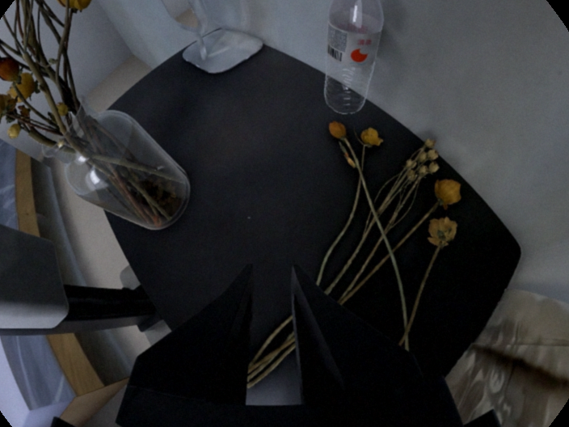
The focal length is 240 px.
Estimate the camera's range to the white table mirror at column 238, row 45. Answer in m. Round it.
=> 0.40
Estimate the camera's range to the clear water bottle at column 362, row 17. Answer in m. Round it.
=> 0.17
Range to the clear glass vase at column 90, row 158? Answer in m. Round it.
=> 0.15
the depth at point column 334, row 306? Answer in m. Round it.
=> 0.07
